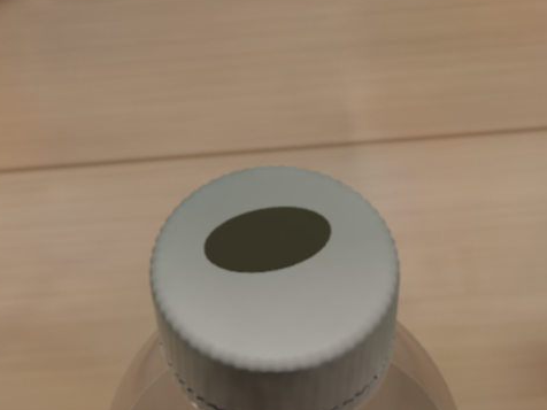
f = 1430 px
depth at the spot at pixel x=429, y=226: 17.2in
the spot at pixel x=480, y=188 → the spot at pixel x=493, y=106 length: 1.3in
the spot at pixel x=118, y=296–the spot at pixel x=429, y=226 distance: 3.8in
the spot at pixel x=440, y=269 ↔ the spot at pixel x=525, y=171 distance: 1.8in
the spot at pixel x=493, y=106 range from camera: 18.3in
